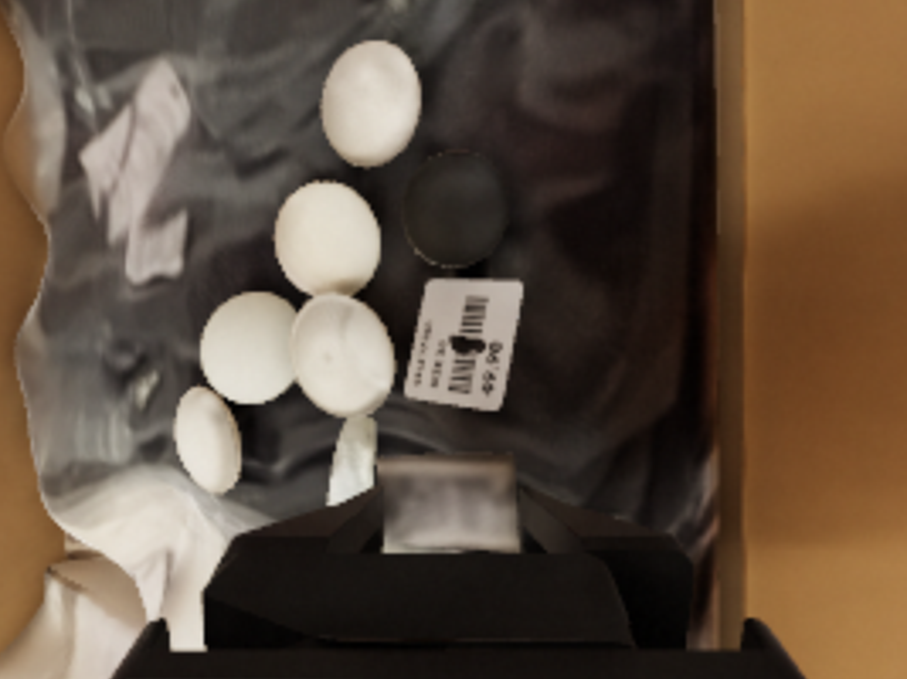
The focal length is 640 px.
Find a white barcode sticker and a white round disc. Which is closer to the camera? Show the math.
White barcode sticker: pixel (480, 300), depth ≈ 21.6 cm
White round disc: pixel (236, 361), depth ≈ 25.0 cm
Compare the depths: 21.6 < 25.0
Answer: white barcode sticker
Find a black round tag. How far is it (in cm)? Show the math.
Location: (443, 191)
Opposite edges: (455, 150), (455, 267)
Apparent span = 267 - 150 = 117 px
Actual span ≈ 4.0 cm
Depth = focal length · actual span / apparent span = 640 · 4.0 / 117 = 21.9 cm
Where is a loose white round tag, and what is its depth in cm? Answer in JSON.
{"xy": [317, 225], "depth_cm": 23.8}
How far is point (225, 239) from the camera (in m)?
0.290
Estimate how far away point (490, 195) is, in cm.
21.6
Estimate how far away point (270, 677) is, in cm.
8.9
